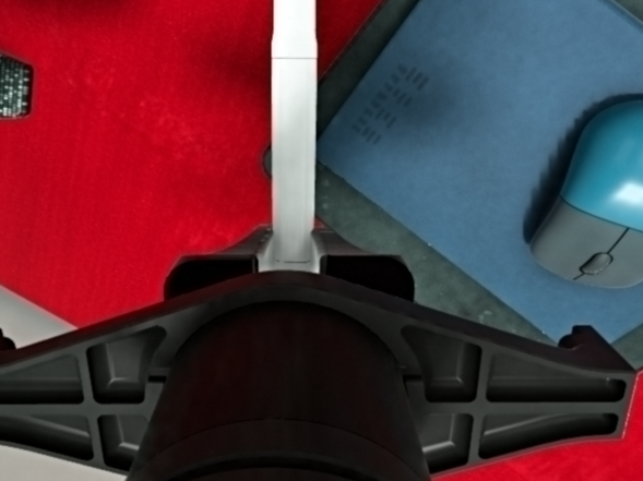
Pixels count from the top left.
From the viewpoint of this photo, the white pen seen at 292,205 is 18.1 cm away.
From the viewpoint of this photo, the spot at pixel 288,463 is 7.2 cm away.
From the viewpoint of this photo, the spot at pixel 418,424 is 12.2 cm away.
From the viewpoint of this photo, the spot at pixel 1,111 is 17.7 cm away.
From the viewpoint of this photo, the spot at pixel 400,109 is 26.6 cm away.
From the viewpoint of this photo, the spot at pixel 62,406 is 11.6 cm away.
